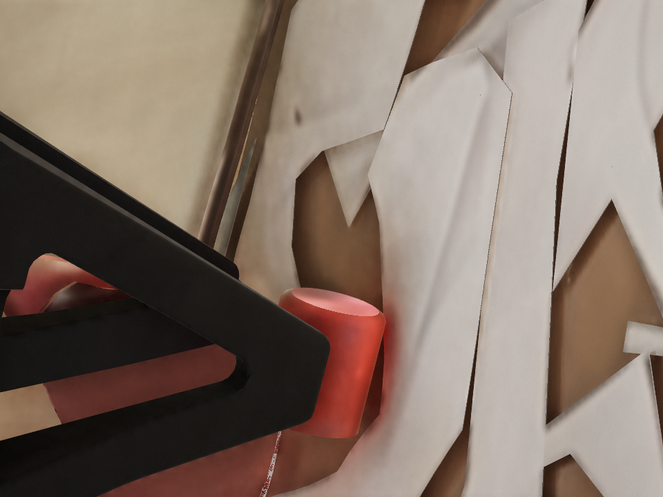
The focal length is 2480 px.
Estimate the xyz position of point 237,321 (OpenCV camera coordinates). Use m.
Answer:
(-0.015, 0.011, 0.388)

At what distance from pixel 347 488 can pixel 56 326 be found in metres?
0.06

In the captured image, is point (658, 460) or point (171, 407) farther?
point (171, 407)

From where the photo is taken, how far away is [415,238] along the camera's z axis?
0.42 m

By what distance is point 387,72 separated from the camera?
1.427 ft

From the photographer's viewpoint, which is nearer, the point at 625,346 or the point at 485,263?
the point at 625,346

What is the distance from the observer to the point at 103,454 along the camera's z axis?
0.38 meters

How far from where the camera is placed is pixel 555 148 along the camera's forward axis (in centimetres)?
38.7

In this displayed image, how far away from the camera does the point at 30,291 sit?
47.3 cm

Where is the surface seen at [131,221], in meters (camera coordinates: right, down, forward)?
(-0.030, -0.004, 0.370)

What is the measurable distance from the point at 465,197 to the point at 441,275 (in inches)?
0.54

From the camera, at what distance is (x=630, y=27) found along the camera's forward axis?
0.37 meters

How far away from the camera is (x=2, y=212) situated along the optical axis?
1.151 ft

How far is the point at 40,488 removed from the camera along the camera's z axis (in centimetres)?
37.3

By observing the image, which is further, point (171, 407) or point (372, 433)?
point (372, 433)

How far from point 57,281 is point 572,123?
129mm

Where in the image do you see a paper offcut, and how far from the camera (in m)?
[466, 112], 0.412 m
